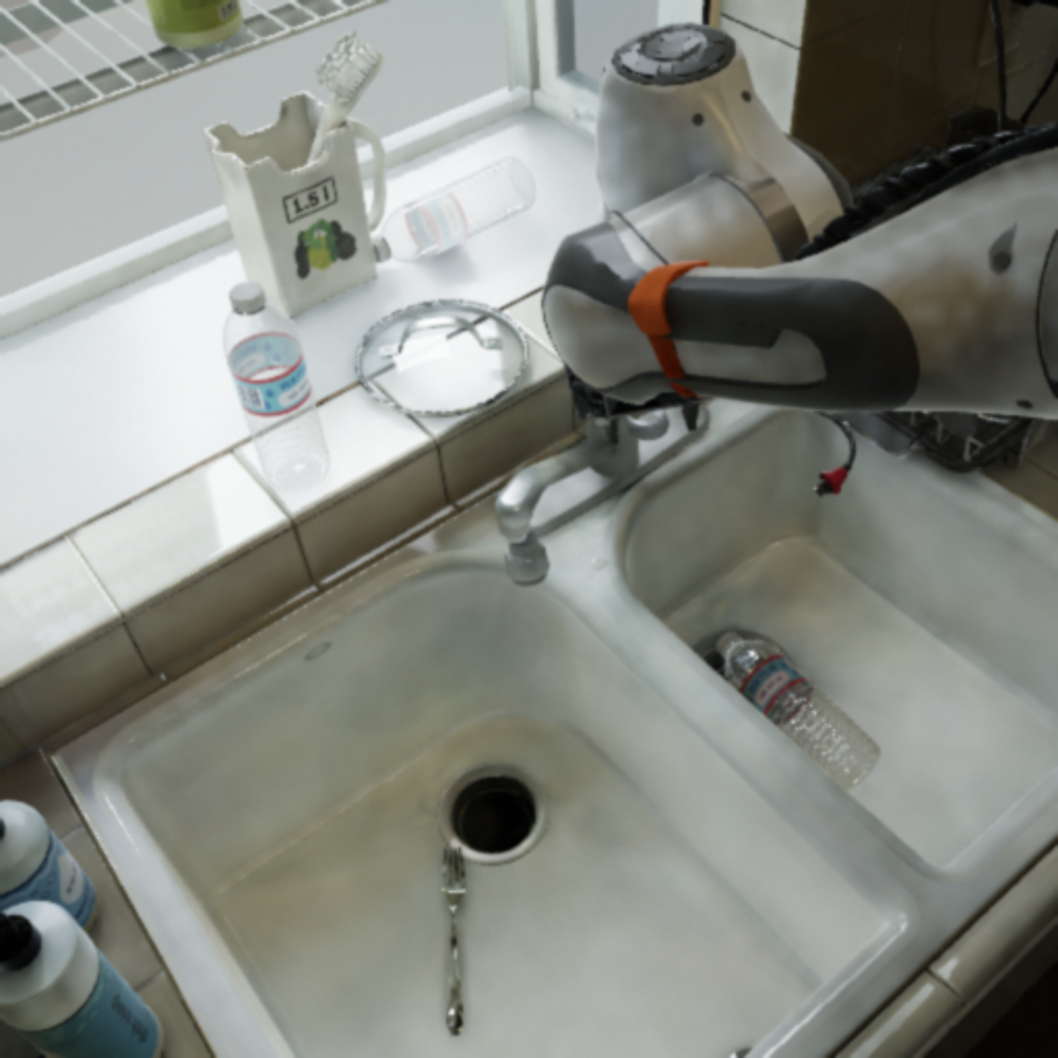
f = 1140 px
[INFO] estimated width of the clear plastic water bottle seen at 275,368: 2.3 inches
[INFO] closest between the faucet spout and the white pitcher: the faucet spout
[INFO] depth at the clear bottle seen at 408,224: 46.4 inches
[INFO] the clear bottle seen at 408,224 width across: 2.3 inches
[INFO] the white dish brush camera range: 41.2 inches
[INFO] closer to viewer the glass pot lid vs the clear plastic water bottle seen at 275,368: the clear plastic water bottle
